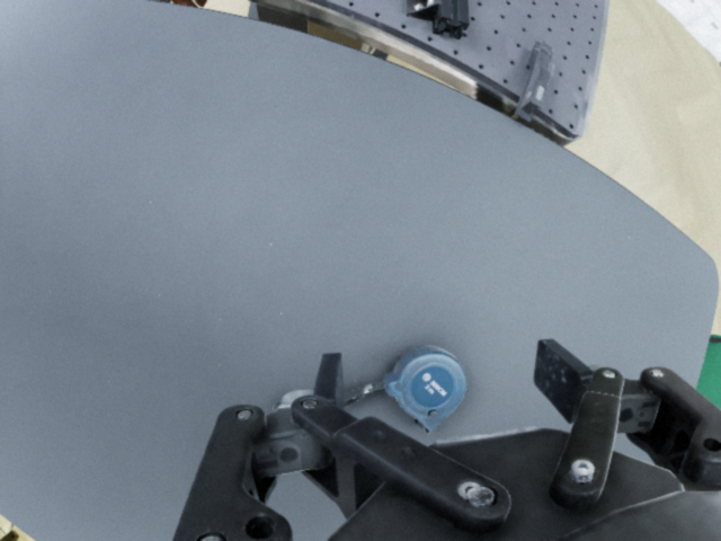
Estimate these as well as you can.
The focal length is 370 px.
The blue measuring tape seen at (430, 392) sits 0.29 meters from the camera.
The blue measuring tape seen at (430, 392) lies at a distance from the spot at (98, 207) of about 0.34 meters.
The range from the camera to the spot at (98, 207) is 0.29 meters.
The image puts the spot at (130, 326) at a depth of 0.29 meters.
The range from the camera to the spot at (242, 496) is 0.07 meters.
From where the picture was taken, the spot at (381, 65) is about 0.32 meters away.
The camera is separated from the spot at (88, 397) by 0.28 meters.
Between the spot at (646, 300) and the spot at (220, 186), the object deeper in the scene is the spot at (646, 300).
